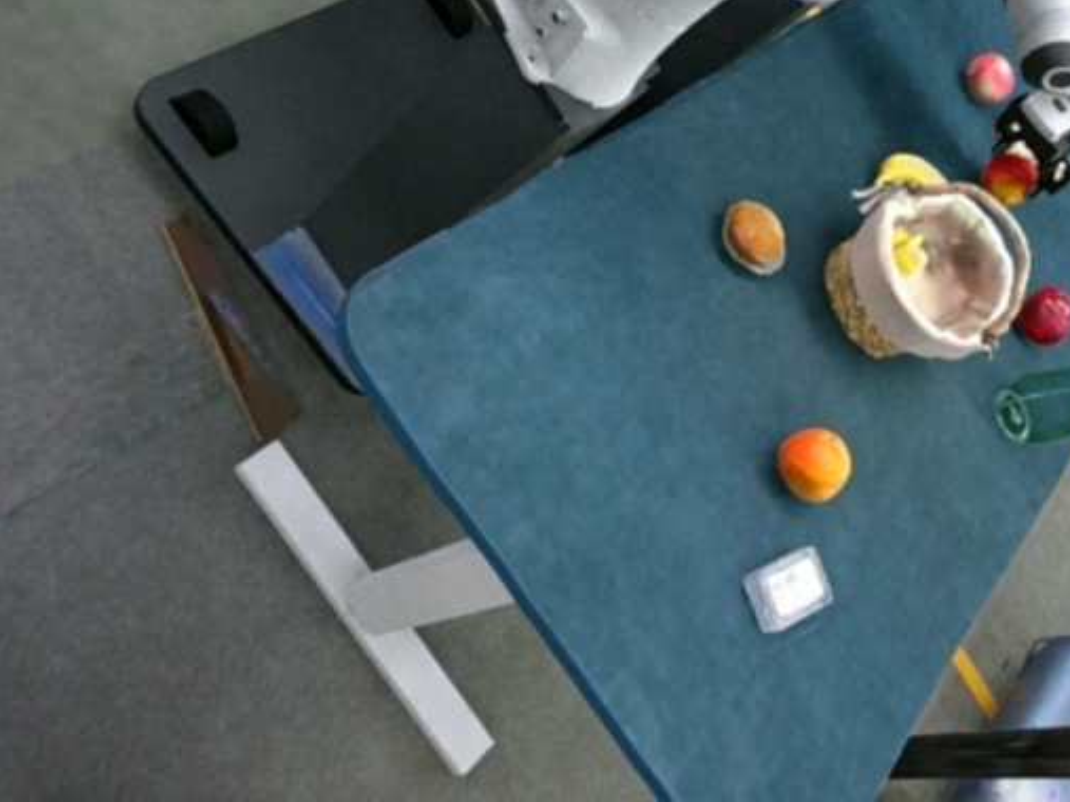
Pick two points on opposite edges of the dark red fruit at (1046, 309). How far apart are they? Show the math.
True size ≈ 8.2 cm
Edge pixels: (1046, 287), (1046, 345)
Apparent size = 345 - 287 = 58 px
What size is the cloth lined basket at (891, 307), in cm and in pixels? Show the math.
True size ≈ 23.7 cm
Edge pixels: (825, 269), (1029, 269)
Apparent size = 1029 - 825 = 204 px
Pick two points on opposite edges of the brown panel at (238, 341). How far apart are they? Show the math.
True size ≈ 36.1 cm
Edge pixels: (177, 218), (282, 428)
Apparent size = √((282 - 177)² + (428 - 218)²) = 235 px
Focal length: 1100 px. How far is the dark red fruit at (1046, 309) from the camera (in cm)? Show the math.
Distance from the camera = focal length × true size / apparent size = 1100 × 8.2 / 58 = 155.5 cm
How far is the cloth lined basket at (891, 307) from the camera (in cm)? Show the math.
Distance from the camera = focal length × true size / apparent size = 1100 × 23.7 / 204 = 127.8 cm
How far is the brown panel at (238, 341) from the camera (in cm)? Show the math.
Distance from the camera = focal length × true size / apparent size = 1100 × 36.1 / 235 = 169.0 cm
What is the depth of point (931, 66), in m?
1.656
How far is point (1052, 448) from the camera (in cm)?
151.1
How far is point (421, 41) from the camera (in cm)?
200.8
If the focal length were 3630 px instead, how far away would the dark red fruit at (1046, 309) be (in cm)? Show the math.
Distance from the camera = focal length × true size / apparent size = 3630 × 8.2 / 58 = 513.2 cm
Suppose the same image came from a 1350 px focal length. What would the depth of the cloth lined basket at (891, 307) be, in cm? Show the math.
Distance from the camera = focal length × true size / apparent size = 1350 × 23.7 / 204 = 156.8 cm
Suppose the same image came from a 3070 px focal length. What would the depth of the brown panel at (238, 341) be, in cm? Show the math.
Distance from the camera = focal length × true size / apparent size = 3070 × 36.1 / 235 = 471.6 cm
